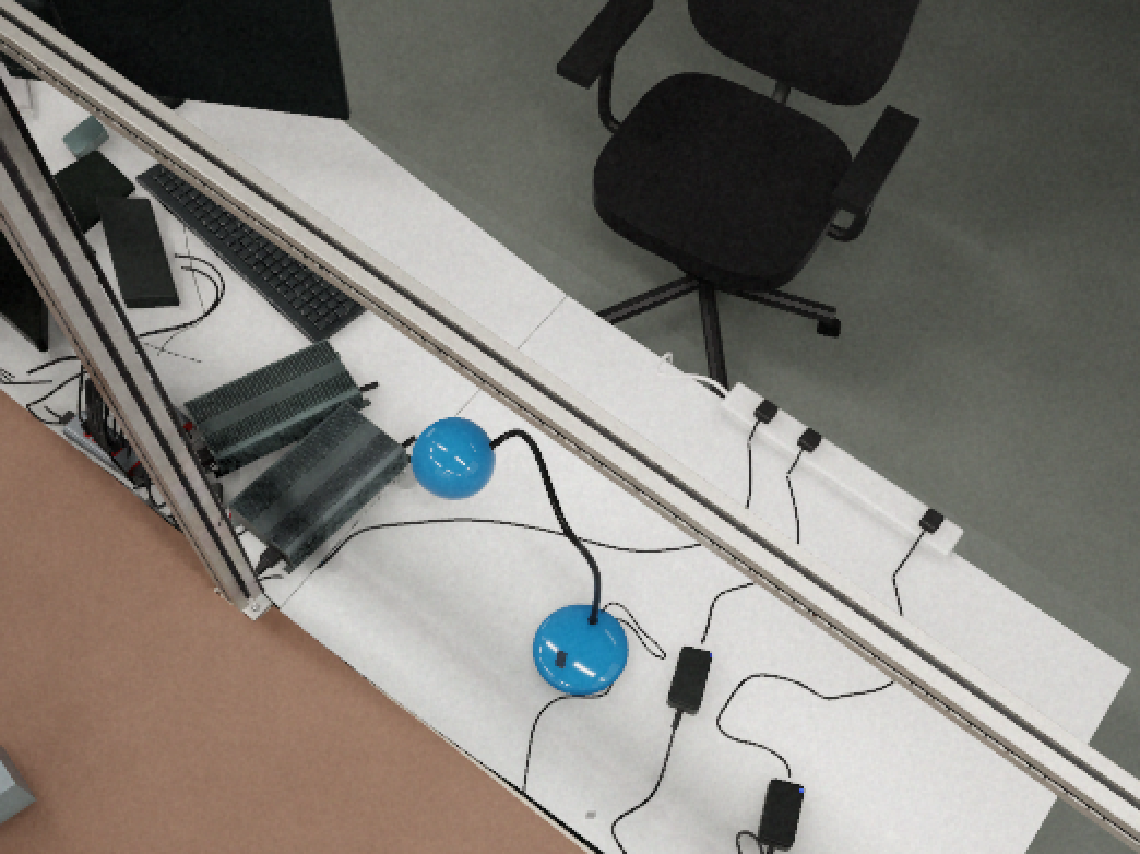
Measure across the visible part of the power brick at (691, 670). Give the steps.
Actual size ≈ 9.2 cm
Opposite edges: (682, 709), (697, 648)
Apparent size = sqrt((697 - 682)^2 + (709 - 648)^2) = 63 px
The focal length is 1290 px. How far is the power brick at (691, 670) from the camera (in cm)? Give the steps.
Depth = focal length * actual size / apparent size = 1290 * 9.2 / 63 = 188.4 cm
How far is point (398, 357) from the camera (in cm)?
206.9
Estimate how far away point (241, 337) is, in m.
2.056
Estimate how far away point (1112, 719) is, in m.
2.682
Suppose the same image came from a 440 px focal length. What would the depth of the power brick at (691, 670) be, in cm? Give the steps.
Depth = focal length * actual size / apparent size = 440 * 9.2 / 63 = 64.3 cm
